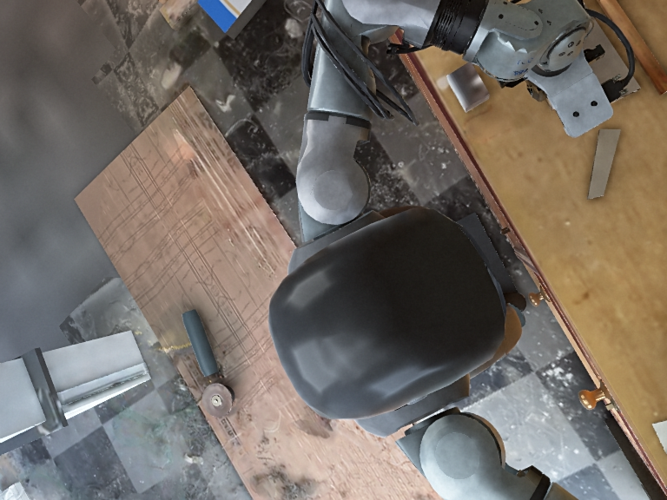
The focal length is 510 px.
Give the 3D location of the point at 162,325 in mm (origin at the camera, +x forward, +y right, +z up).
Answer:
(1806, -604, -269)

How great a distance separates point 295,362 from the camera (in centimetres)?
29.1

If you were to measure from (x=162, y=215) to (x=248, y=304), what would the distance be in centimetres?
44.8

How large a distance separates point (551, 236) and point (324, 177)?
36.6cm

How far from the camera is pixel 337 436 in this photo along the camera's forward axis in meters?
1.611

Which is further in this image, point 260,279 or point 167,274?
point 167,274

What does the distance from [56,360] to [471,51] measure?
1.511 meters

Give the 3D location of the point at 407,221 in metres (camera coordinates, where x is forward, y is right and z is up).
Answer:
(0.302, 0.044, 0.017)

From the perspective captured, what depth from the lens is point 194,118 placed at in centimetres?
174.9

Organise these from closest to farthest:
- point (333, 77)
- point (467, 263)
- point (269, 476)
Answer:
point (467, 263) → point (333, 77) → point (269, 476)

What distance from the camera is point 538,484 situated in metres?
0.422

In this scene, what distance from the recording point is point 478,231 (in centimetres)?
146.6

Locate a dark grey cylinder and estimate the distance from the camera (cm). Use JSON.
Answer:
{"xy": [206, 349], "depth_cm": 170.1}

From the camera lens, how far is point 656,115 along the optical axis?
64.1 centimetres

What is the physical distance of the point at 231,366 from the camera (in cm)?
172.5

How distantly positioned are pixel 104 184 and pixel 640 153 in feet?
5.690

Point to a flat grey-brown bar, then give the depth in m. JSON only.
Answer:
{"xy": [601, 178], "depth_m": 0.653}

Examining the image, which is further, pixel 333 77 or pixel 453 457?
pixel 333 77

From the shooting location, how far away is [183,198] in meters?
1.769
